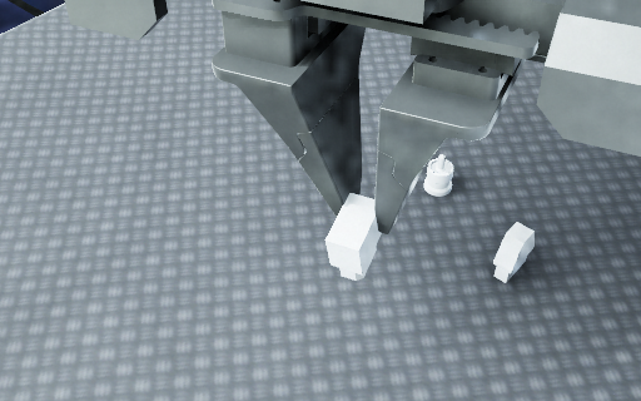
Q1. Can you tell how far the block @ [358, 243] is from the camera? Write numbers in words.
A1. two hundred forty-seven millimetres

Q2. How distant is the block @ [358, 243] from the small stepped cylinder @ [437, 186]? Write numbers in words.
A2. one hundred fifty-one millimetres

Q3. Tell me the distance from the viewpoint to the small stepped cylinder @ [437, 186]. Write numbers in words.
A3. three hundred eighty-nine millimetres

